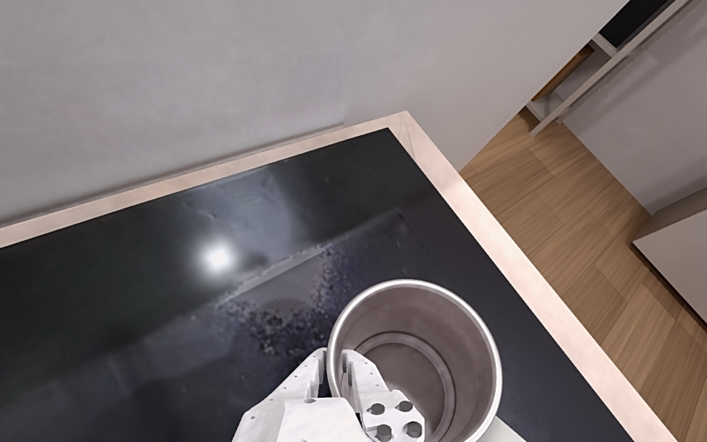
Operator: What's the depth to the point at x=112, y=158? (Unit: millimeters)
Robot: The camera is 255mm from the point at x=112, y=158.
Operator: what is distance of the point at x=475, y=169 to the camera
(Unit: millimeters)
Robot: 1673mm from the camera.
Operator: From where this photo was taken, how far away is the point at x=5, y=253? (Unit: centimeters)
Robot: The depth is 24.2cm.
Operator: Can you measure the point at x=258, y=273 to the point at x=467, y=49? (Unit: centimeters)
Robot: approx 36.9cm
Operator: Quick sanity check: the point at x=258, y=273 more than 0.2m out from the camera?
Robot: Yes
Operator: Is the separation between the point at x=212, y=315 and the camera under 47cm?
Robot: Yes
